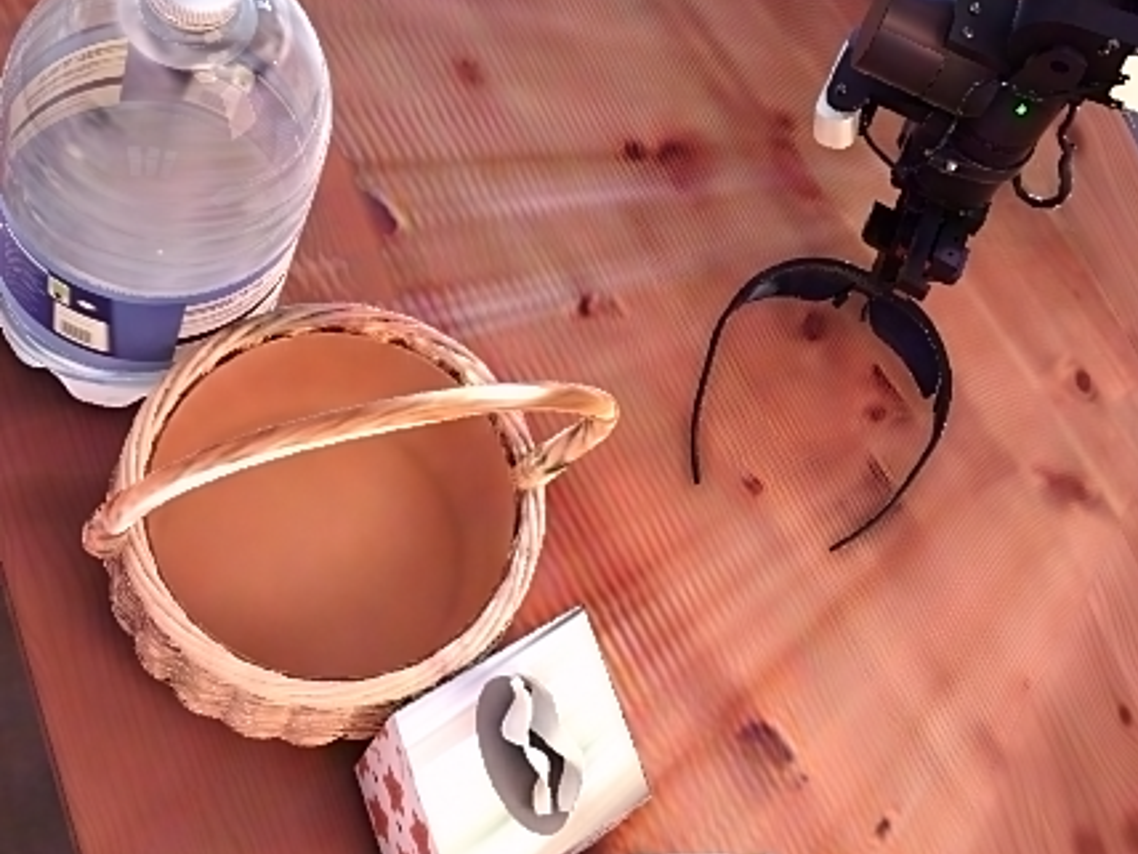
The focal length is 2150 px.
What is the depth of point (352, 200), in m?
1.253
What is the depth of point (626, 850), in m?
1.136
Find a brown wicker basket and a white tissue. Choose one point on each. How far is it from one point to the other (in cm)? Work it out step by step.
Brown wicker basket: pixel (280, 607), depth ≈ 111.3 cm
White tissue: pixel (514, 727), depth ≈ 101.2 cm
Difference across the image ≈ 14.1 cm
Depth difference = 111.3 - 101.2 = 10.1 cm
Straight-line distance = √(difference across the image² + depth difference²) = √(14.1² + 10.1²) = 17.3 cm
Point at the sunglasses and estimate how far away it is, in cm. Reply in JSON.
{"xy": [788, 280], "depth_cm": 131.2}
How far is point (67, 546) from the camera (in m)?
1.106
